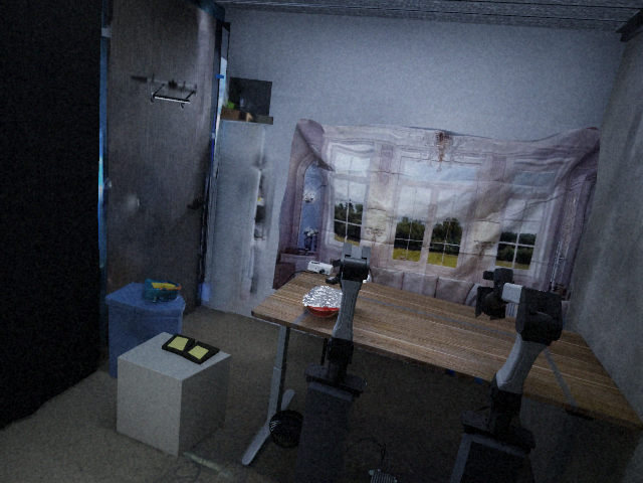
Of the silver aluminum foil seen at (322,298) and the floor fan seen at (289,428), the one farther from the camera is the floor fan.
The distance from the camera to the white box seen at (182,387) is 1.82 m.
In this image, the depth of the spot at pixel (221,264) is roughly 3.41 m.
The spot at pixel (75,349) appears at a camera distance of 2.23 m.
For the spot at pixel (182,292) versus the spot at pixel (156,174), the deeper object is the spot at pixel (182,292).
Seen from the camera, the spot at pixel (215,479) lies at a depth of 1.83 m.
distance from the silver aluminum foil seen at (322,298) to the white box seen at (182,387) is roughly 0.79 m
